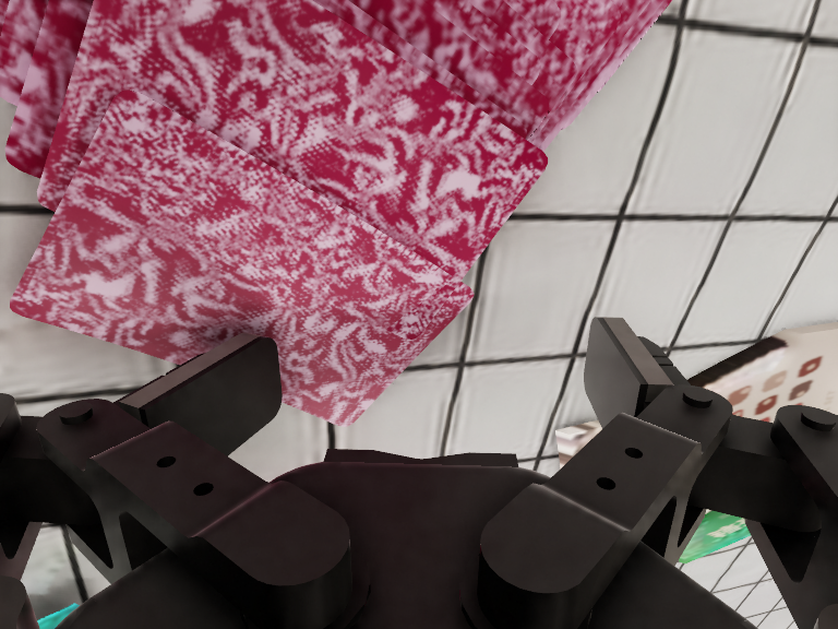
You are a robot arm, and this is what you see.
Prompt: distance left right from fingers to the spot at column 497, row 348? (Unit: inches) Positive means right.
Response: 0.8

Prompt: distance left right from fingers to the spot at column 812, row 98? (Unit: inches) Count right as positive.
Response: 4.0

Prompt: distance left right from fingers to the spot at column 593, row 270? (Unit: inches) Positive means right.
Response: 1.9

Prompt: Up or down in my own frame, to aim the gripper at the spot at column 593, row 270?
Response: up

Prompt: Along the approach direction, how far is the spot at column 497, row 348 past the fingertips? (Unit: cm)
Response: 1.1

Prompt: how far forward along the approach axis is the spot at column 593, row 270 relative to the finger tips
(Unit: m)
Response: 0.014

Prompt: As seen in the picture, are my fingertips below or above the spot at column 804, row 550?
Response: above

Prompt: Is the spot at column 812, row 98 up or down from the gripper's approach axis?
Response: up

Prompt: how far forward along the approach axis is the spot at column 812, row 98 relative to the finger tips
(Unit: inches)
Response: 0.8

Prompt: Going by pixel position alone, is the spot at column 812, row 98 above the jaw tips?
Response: yes

